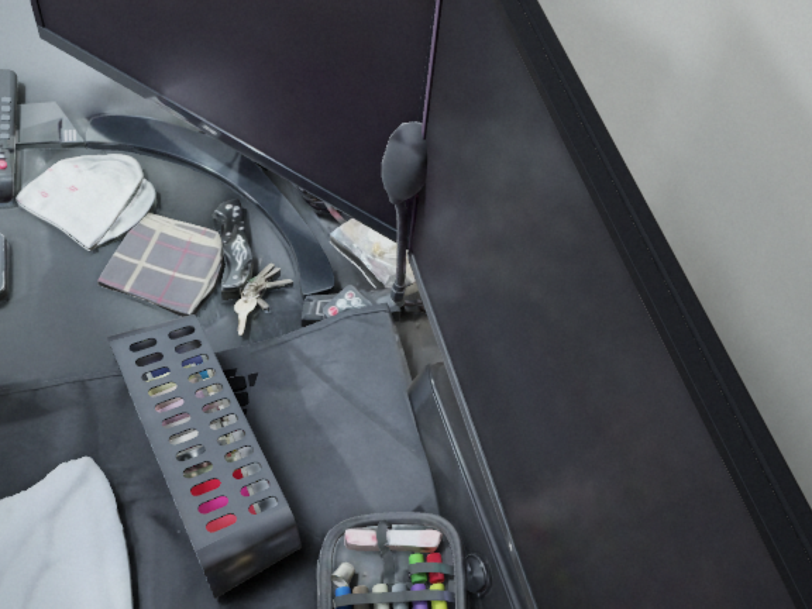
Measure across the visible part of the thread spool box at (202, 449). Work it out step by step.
Physical size: about 8.0 cm
Opposite edges: (160, 467), (252, 430)
Size in pixels = sqrt((252 - 160)^2 + (467 - 430)^2) = 99 px
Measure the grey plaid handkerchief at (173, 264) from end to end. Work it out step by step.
Physical size: about 11.4 cm
Opposite edges: (120, 244), (218, 281)
Size in pixels = sqrt((218 - 120)^2 + (281 - 244)^2) = 105 px
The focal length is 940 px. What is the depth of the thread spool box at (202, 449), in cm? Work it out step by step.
Depth = focal length * physical size / size in pixels = 940 * 8.0 / 99 = 76.0 cm
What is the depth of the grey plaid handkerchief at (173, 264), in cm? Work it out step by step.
Depth = focal length * physical size / size in pixels = 940 * 11.4 / 105 = 102.1 cm
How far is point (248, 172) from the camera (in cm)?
109.1
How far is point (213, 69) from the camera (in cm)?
92.9
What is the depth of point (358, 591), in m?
0.78
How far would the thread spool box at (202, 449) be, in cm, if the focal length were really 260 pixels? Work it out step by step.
Depth = focal length * physical size / size in pixels = 260 * 8.0 / 99 = 21.0 cm
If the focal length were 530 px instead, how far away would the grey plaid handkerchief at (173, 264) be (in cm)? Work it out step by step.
Depth = focal length * physical size / size in pixels = 530 * 11.4 / 105 = 57.5 cm
